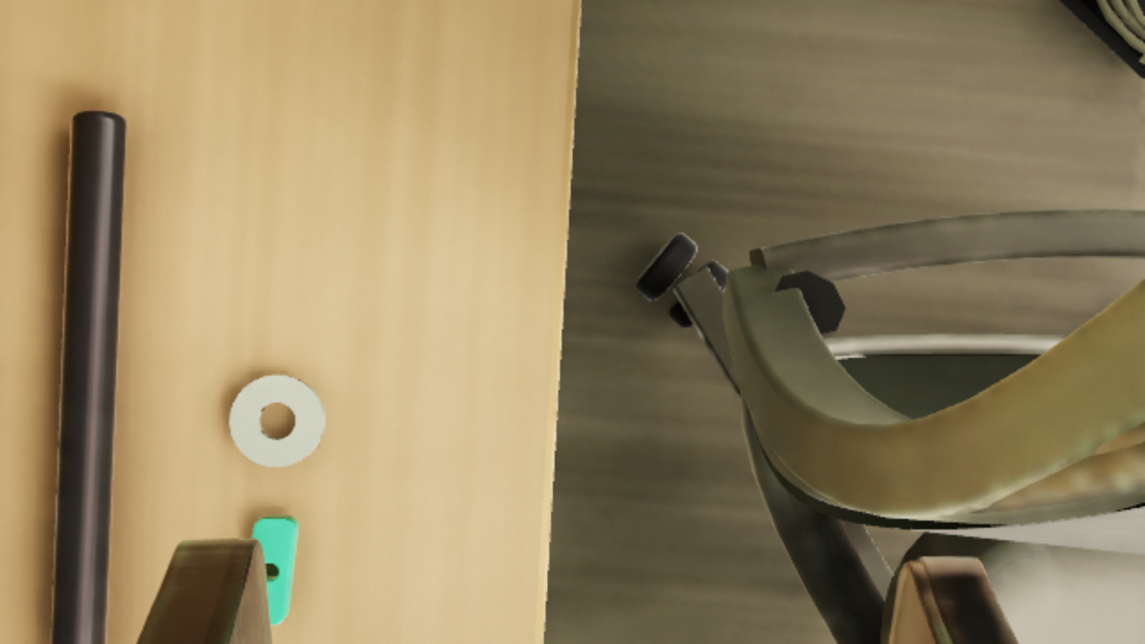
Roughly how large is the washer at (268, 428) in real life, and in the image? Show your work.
Actual size: about 2.0 cm
Opposite edges: (243, 454), (311, 386)
Size in pixels = sqrt((311 - 243)^2 + (454 - 386)^2) = 96 px
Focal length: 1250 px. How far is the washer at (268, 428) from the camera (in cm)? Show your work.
Depth = focal length * actual size / size in pixels = 1250 * 2.0 / 96 = 26.0 cm
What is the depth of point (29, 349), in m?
0.270
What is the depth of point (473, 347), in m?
0.272
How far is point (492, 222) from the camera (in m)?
0.272
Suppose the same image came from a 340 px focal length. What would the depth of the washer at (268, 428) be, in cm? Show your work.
Depth = focal length * actual size / size in pixels = 340 * 2.0 / 96 = 7.1 cm
